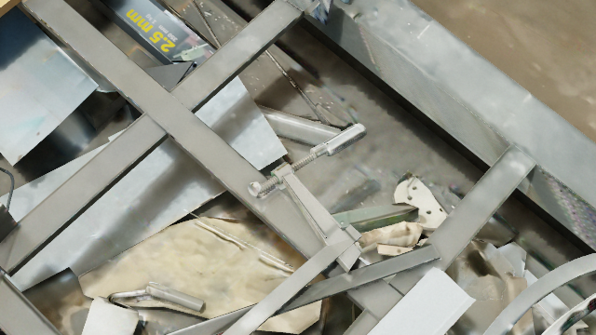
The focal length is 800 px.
So how far away from us is the surface at (x=240, y=234) in this picture (metres)? 1.43 metres
Which one is closer to the lens, the small white block at (x=108, y=317) or the white plank at (x=440, y=313), in this image? the white plank
closer to camera: the surface at (x=275, y=300) or the surface at (x=277, y=255)? the surface at (x=275, y=300)
